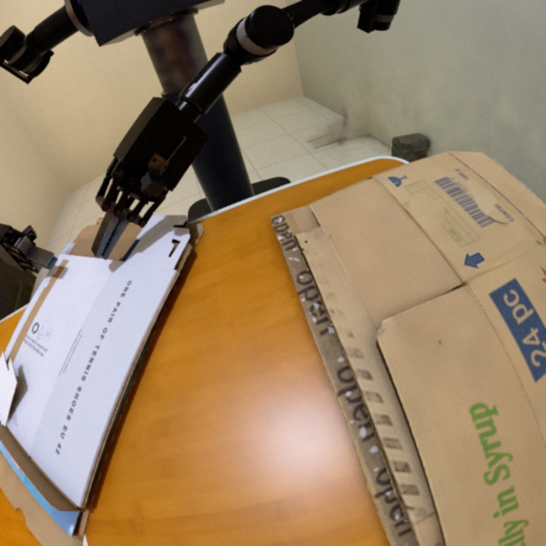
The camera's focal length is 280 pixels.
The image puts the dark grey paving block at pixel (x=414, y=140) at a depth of 126.8 cm.
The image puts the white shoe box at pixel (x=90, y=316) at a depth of 30.8 cm.
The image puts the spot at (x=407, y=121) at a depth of 137.4 cm.
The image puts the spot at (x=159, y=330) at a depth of 30.4 cm.
